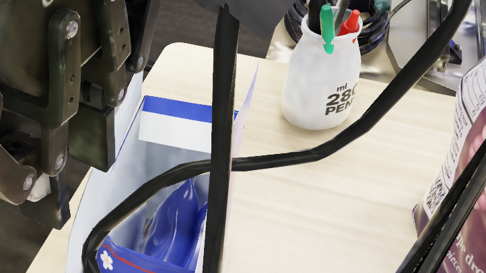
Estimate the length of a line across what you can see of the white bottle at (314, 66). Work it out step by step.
Physical span: about 6.2 cm
Edges: (288, 62), (359, 74)
Span in the image = sqrt((359 - 288)^2 + (74 - 62)^2) = 72 px
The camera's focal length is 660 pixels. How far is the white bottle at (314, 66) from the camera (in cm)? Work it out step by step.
Distance = focal length * physical span / span in the image = 660 * 6.2 / 72 = 56.8 cm
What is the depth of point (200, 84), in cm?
66.3
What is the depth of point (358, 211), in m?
0.541
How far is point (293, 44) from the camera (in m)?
0.820
